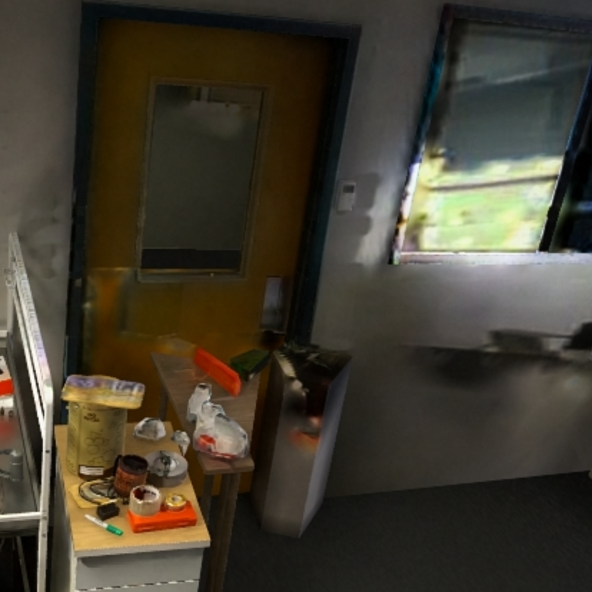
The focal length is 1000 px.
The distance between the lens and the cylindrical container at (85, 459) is 3.10 meters.
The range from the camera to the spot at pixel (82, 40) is 3.46 meters.
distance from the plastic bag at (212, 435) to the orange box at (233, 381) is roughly 0.42 meters
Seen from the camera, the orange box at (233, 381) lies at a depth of 3.84 meters.
